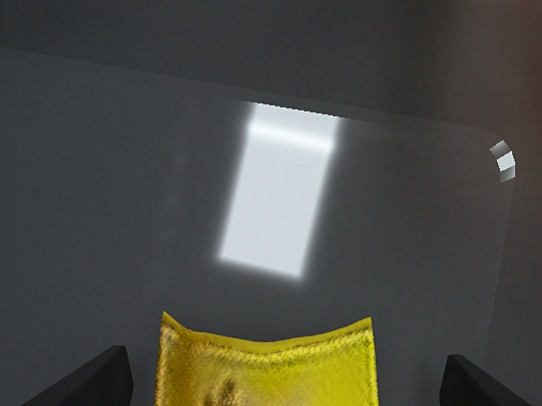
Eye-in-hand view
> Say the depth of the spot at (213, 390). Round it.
11 centimeters from the camera.
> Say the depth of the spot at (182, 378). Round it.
11 centimeters from the camera.
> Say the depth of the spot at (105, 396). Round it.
9 centimeters from the camera.
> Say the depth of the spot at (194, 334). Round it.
11 centimeters from the camera.
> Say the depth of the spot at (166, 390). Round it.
11 centimeters from the camera.
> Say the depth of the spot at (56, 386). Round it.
8 centimeters from the camera.
